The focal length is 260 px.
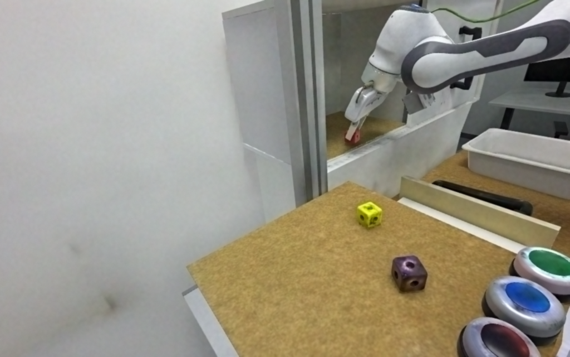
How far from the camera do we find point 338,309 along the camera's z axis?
0.36 meters

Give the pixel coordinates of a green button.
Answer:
(548, 259)

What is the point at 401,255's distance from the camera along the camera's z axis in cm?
43.1

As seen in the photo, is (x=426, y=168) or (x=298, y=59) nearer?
(x=298, y=59)

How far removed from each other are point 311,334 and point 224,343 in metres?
0.55

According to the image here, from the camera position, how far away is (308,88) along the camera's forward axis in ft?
1.71

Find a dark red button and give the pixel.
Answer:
(505,342)

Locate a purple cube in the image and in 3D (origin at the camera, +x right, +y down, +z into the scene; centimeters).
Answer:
(403, 276), at (16.1, 13.3, 35.7)

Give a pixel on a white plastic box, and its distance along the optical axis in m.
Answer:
(521, 168), 0.929 m

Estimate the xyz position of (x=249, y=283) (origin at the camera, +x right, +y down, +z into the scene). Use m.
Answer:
(-0.056, 0.164, 0.413)

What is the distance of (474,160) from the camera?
104.7cm

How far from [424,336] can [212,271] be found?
31.6 centimetres

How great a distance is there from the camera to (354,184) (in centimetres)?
63.2

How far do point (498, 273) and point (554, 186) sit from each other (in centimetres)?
77.0

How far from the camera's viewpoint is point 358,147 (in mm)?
800

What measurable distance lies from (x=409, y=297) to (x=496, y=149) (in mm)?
1162

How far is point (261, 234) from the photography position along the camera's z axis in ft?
1.68

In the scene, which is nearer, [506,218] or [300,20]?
[300,20]

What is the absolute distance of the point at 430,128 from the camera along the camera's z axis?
95.5 cm

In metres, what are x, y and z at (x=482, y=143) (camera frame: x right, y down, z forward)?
(0.874, -0.154, 1.165)

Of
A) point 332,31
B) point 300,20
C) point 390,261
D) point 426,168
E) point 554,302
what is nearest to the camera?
point 554,302

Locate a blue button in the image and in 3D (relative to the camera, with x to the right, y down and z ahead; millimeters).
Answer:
(545, 332), at (281, 165, 284)
